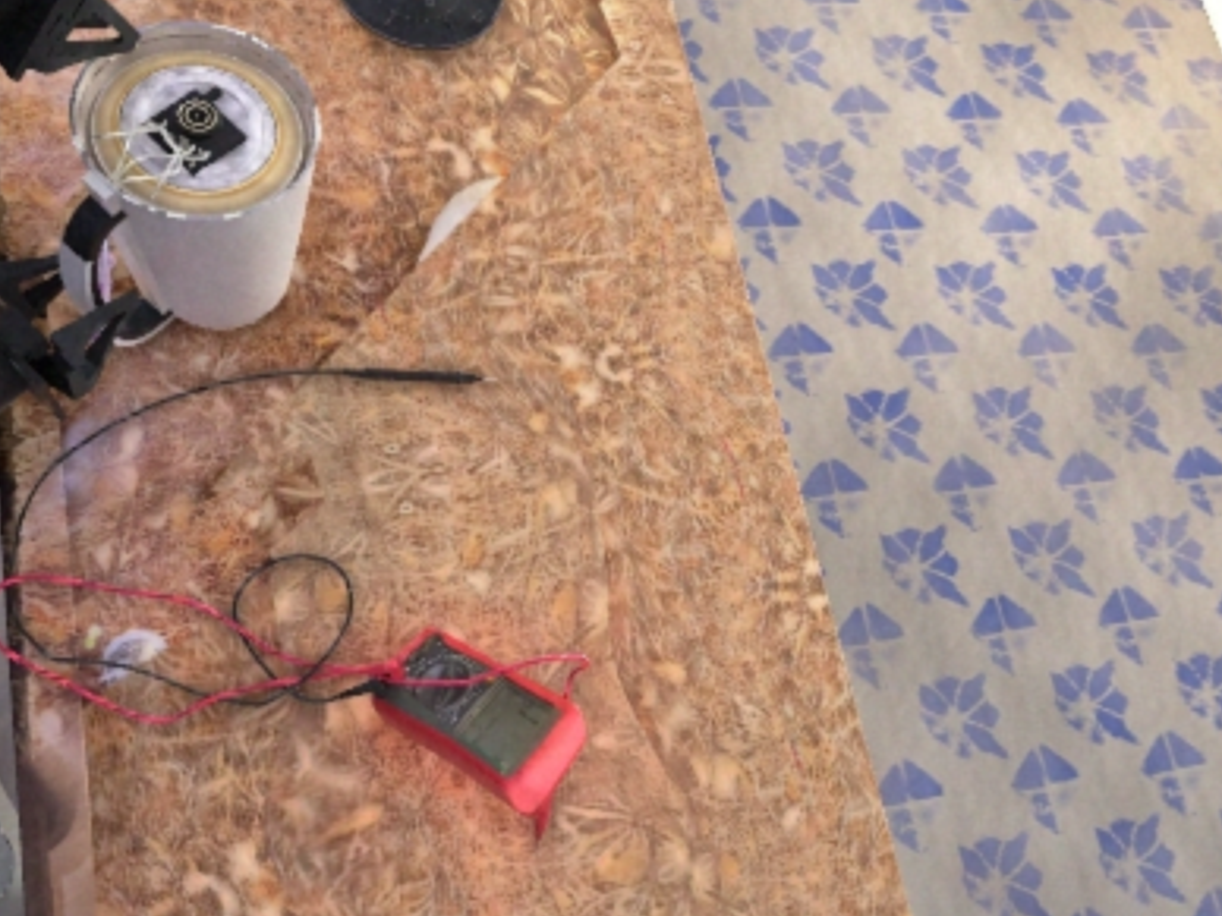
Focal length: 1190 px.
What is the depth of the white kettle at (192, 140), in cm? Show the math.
Real span ≈ 22.2 cm
Edges: (181, 317), (201, 22)
Span in the image = √((201 − 181)² + (317 − 22)²) = 296 px
Depth = focal length × real span / span in the image = 1190 × 22.2 / 296 = 89.2 cm
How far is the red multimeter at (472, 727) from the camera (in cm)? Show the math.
Real span ≈ 8.0 cm
Edges: (450, 761), (511, 670)
Span in the image = √((511 − 450)² + (761 − 670)²) = 110 px
Depth = focal length × real span / span in the image = 1190 × 8.0 / 110 = 86.5 cm
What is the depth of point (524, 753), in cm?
84.2
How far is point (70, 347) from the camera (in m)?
0.83
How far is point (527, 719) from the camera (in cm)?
86.0
